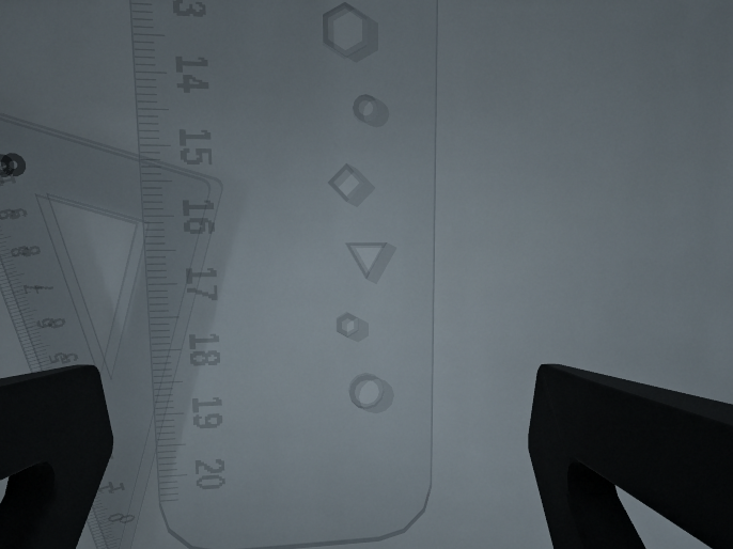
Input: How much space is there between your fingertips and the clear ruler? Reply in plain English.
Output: The fingertips are 2.1 centimeters from the clear ruler.
